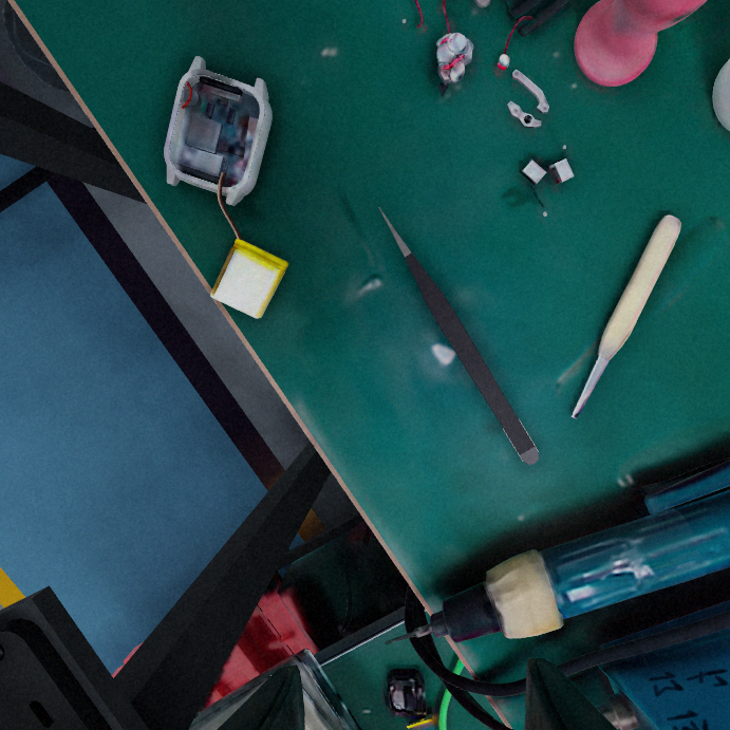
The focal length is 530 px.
[request] Would the wired battery located at x=238, y=287 make it through a 5 cm-wide passage?
a: Yes
b: No
[reply] a
[request] Depth to the black pointed tweezers, please.
a: 13.0 cm
b: 24.5 cm
[reply] b
[request] So how far away from us is the pink stand in this picture?
a: 20.5 cm
b: 89.1 cm
c: 33.4 cm
d: 54.6 cm
[reply] a
